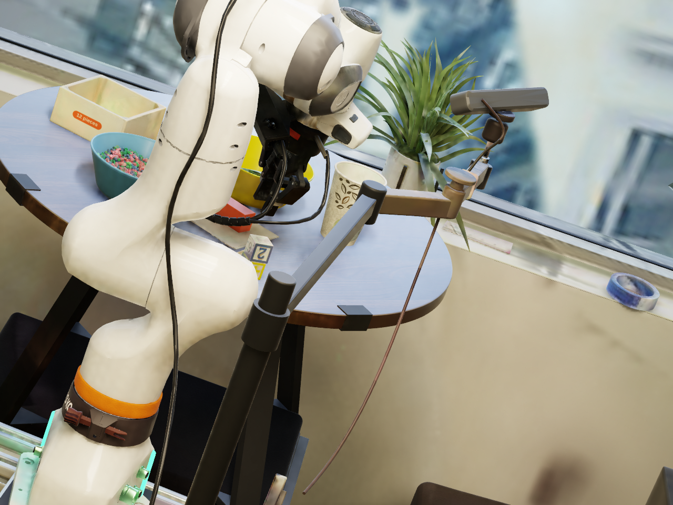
**Question:** how far is it the blue ring at 626,280 to point 326,168
**Answer:** 130 cm

**Question:** What's the z-distance of the blue ring at 626,280 from the camera?
**Answer:** 442 cm

**Question:** What depth does the camera see the green potted plant at 408,169 at?
**Answer:** 429 cm

**Question:** Please report the distance between the lens and point 326,168.
**Answer:** 327 cm

